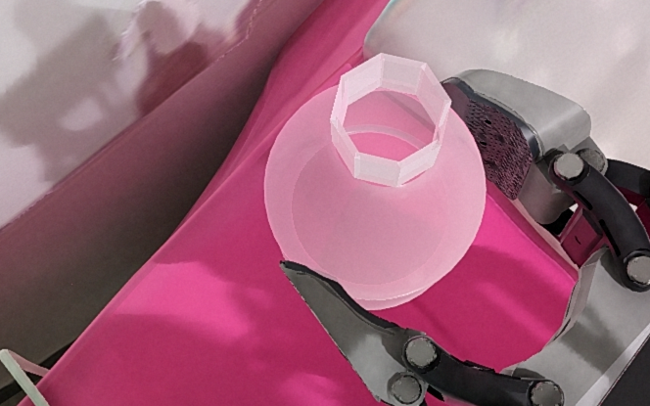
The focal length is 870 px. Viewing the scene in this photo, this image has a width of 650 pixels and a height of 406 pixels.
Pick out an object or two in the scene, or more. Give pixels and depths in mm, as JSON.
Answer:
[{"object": "pale grey-green cord", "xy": [15, 365], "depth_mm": 425}, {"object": "translucent pink bottle", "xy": [394, 178], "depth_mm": 181}]

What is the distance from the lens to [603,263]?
233 millimetres

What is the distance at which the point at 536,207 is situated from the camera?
0.264 meters

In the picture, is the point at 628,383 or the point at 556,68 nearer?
the point at 628,383

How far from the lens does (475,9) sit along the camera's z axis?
425mm

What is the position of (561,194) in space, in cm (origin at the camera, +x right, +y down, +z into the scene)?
(6.6, -0.2, 24.2)

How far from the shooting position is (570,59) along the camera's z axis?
16.33 inches

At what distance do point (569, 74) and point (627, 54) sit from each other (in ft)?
0.102

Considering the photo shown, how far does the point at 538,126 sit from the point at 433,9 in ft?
0.677

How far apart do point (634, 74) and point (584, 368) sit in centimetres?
23.0

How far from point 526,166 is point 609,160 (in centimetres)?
2.6

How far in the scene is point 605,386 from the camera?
0.224 metres

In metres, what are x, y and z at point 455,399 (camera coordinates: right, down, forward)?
(0.034, 0.051, 0.228)

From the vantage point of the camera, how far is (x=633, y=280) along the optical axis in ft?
0.736

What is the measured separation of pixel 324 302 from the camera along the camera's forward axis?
24.4 centimetres

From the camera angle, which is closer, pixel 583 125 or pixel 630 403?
pixel 630 403

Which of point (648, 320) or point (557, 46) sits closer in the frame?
point (648, 320)

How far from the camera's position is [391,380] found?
238 mm
